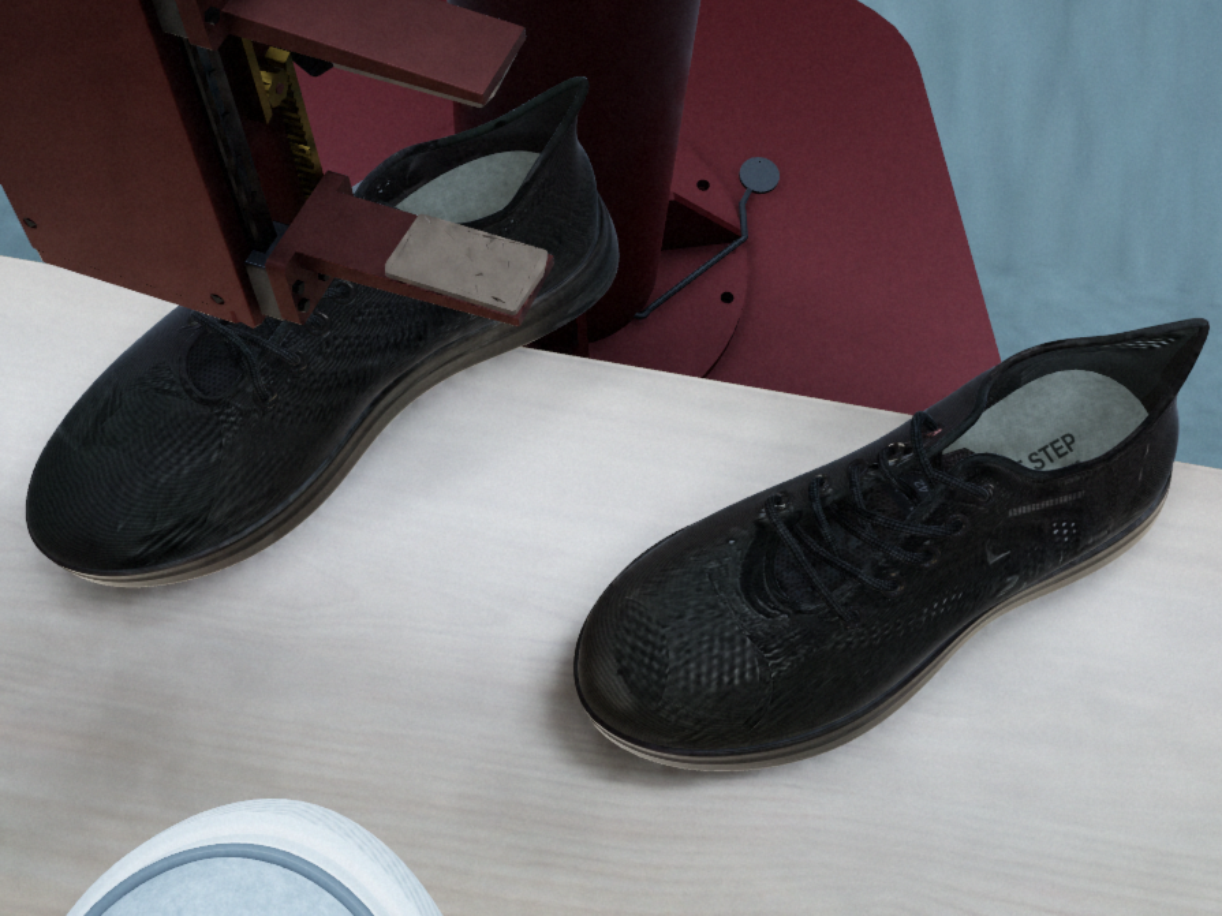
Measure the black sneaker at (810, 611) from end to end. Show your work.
Real span ≈ 26.0 cm
Edge pixels: (595, 724), (1179, 418)
Apparent span = √((1179 - 595)² + (724 - 418)²) = 659 px
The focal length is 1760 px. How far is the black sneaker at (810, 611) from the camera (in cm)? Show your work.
Distance = focal length · real span / apparent span = 1760 · 26.0 / 659 = 69.4 cm
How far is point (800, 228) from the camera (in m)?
1.20
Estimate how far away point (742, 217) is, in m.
1.19
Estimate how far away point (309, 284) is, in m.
0.49
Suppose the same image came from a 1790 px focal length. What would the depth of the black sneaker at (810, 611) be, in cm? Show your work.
Distance = focal length · real span / apparent span = 1790 · 26.0 / 659 = 70.6 cm
